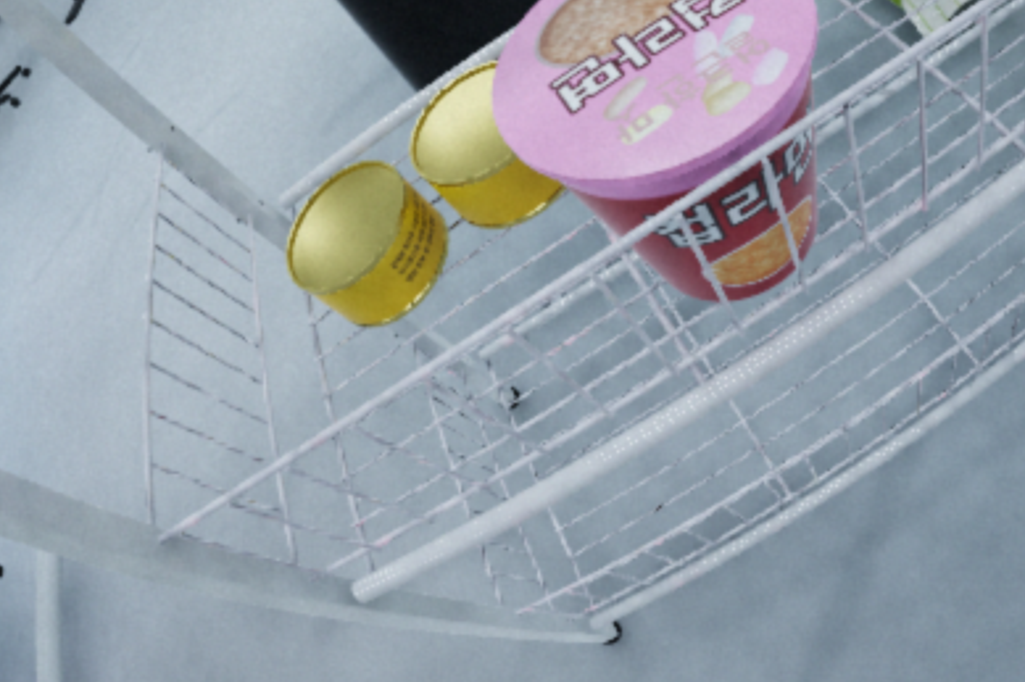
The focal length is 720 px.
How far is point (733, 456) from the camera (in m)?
0.560
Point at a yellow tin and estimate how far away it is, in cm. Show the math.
Pixel: (343, 248)
Opposite edges: (316, 298), (419, 195)
Apparent size = √((419 − 316)² + (298 − 195)²) = 146 px
Real size ≈ 6.9 cm
Depth = focal length × real size / apparent size = 720 × 6.9 / 146 = 34.0 cm
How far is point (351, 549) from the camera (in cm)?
66.1
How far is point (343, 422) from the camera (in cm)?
18.5
